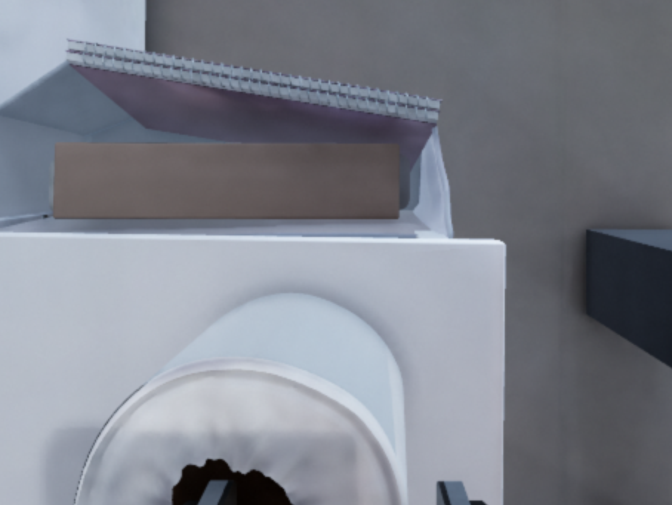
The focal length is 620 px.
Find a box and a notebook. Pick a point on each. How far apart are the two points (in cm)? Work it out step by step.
Box: at (338, 190), depth ~ 49.3 cm
Notebook: at (261, 117), depth ~ 55.7 cm
Gap across the image ~ 9.4 cm
Depth gap = 55.7 - 49.3 = 6.4 cm
Distance = sqrt(gap across the image**2 + depth gap**2) = sqrt(9.4**2 + 6.4**2) = 11.4 cm
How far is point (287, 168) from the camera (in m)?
0.49
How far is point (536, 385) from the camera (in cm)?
103.0
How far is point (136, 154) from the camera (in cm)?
49.1
